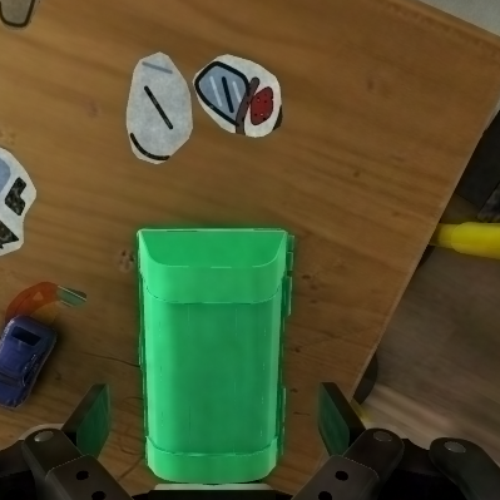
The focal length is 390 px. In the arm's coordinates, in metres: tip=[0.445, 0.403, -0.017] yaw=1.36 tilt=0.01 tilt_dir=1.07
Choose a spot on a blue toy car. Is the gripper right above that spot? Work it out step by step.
Blue toy car: at (25, 359)
Where the gripper would land: (214, 379)
Offset right in the image: about -0.125 m
Offset up in the image: about -0.021 m, ignoring height (the point only appears above the landing spot because of the viewpoint)
Image right, in the arm's axes = (cos(yaw), sin(yaw)) = (cos(1.36), sin(1.36)) = (0.209, 0.978)
Image up, in the arm's axes = (-sin(yaw), cos(yaw)) = (-0.978, 0.209)
Move = offset right * image right + offset up * image up = -0.125 * (0.209, 0.978) + (-0.021) * (-0.978, 0.209) = (-0.006, -0.127) m
Target = tip + move = (0.445, 0.403) + (-0.006, -0.127) = (0.439, 0.276) m
Distance to move = sqrt((-0.006)^2 + (-0.127)^2) = 0.127 m
Lined up (within 0.02 m)? 0.127 >= 0.02, so no
